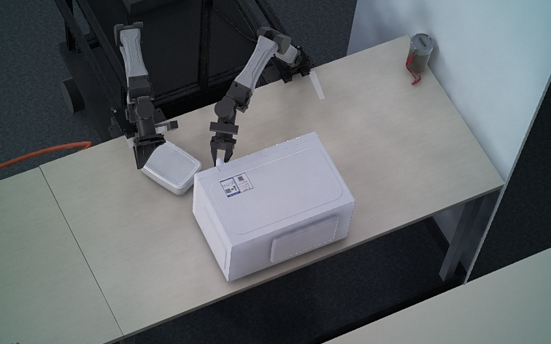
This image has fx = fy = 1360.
Relative to the camera, the grey canister lid at <419, 46> sits at a depth of 16 feet.
Relative to the camera, the white plastic container at <171, 187> sits at a depth of 15 feet.
Relative to the camera, the white microwave at <298, 216> sits at a depth of 14 feet.
Relative to the camera, the point at <3, 296> sits at a depth of 14 feet.
